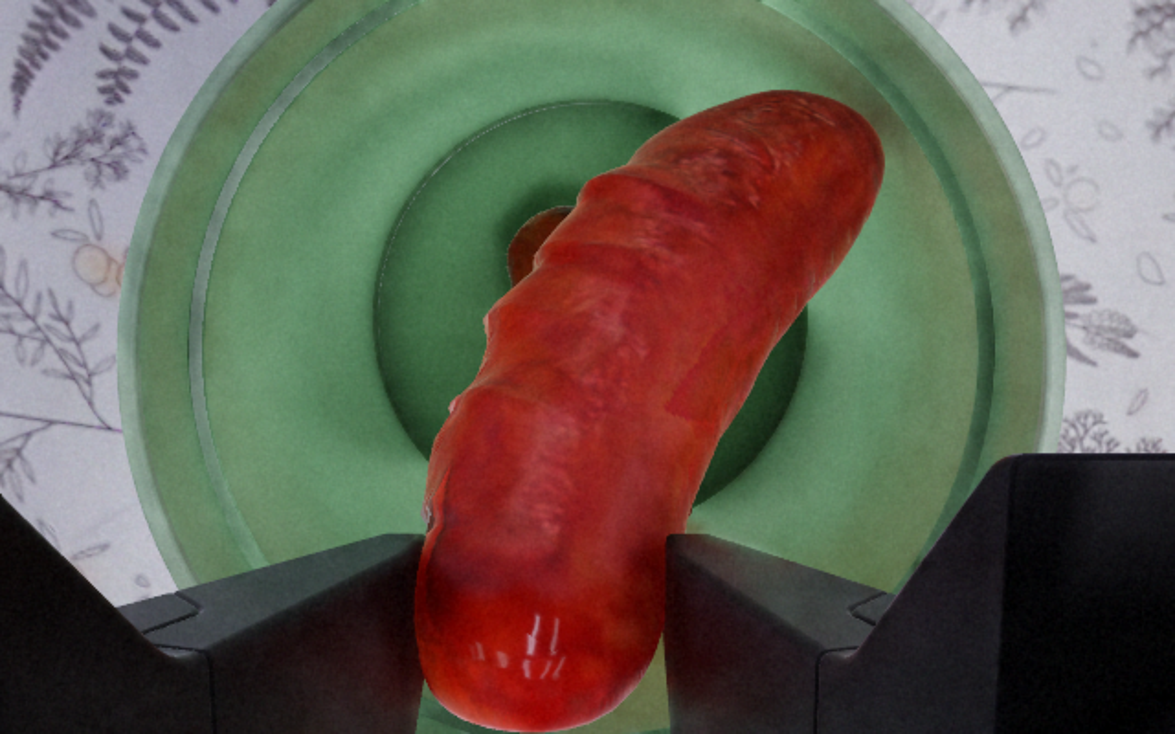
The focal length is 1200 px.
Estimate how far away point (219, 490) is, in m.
0.150
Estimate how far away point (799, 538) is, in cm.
20.2
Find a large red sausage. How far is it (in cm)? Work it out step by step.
Location: (716, 211)
Edge pixels: (484, 328), (717, 442)
Size in pixels = sqrt((717 - 484)^2 + (442 - 328)^2) = 259 px
True size: about 2.8 cm
Depth = focal length * true size / size in pixels = 1200 * 2.8 / 259 = 13.0 cm
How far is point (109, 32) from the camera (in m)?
0.283
